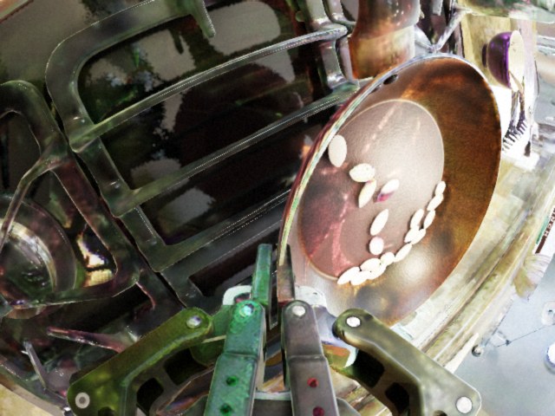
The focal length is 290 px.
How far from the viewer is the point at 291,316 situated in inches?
3.64

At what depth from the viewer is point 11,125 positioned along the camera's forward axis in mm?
137

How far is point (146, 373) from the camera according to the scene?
73 mm

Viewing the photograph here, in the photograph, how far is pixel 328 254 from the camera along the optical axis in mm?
191

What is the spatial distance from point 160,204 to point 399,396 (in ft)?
0.69

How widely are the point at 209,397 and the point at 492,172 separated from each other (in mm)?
244

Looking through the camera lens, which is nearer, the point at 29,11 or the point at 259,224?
the point at 29,11

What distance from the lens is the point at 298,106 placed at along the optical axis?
24.8 centimetres

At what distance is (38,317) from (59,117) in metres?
0.19

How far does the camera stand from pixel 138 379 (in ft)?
0.23

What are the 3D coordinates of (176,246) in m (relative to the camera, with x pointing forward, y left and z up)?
(0.197, 0.073, -0.028)

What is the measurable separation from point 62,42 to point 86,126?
0.06 metres

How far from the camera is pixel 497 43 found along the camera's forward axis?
12.67 inches

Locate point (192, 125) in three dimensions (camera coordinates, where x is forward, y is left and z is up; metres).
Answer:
(0.210, 0.067, 0.064)

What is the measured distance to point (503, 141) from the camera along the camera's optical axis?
522mm

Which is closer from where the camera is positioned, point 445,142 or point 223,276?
point 445,142

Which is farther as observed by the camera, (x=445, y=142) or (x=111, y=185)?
(x=445, y=142)

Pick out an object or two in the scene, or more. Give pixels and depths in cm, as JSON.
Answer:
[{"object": "bowl", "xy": [503, 55], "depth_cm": 31.7}, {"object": "stove grate", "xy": [97, 217], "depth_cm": 17.4}]
